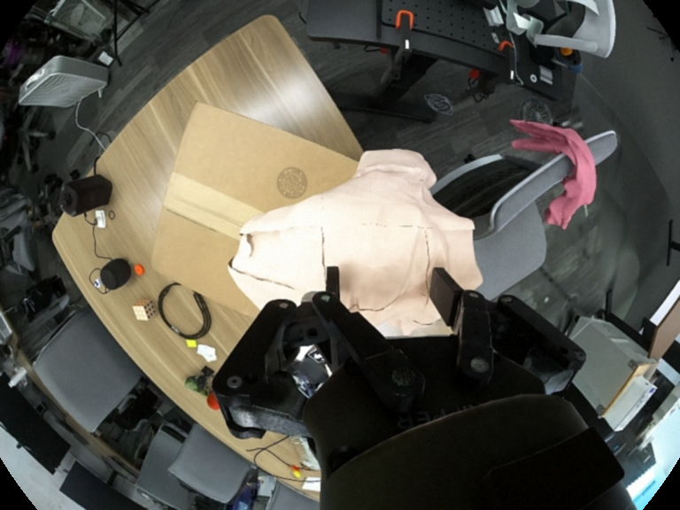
Question: Give the depth of the black prism @ (72,204) relative to the camera. Say it as you would aloud.
Answer: five hundred twelve millimetres

Question: Can you tell if the coiled black cable @ (159,306) is closer to the camera than the spot at pixel (367,216)? Return a boolean.
Answer: false

Question: At what distance from the camera does the black round speaker @ (120,274) appear? Say it as you would aloud.
Answer: six hundred eighty-four millimetres

